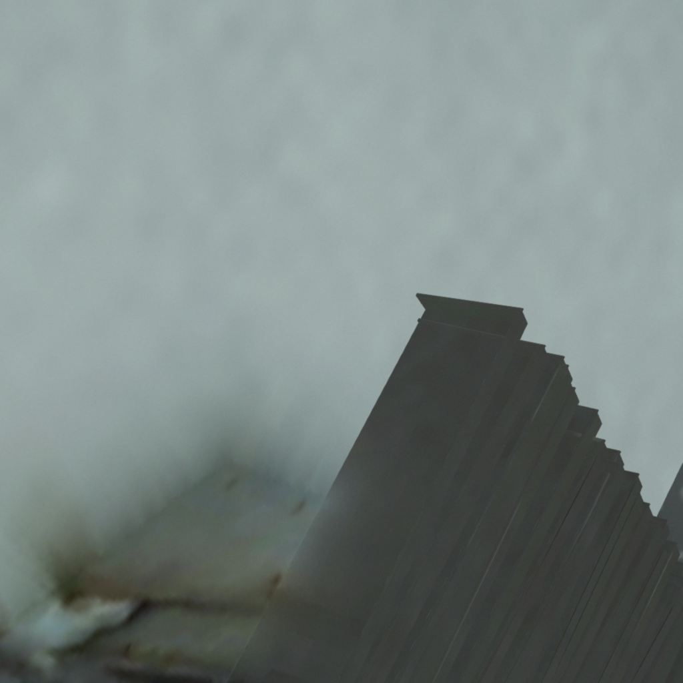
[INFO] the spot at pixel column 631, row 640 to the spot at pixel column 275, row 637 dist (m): 0.4
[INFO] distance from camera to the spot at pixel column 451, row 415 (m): 2.2
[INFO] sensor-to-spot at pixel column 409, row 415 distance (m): 2.2
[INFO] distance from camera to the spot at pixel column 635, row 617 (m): 2.4
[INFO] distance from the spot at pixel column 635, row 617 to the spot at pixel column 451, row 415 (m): 0.3
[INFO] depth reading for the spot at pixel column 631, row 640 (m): 2.4
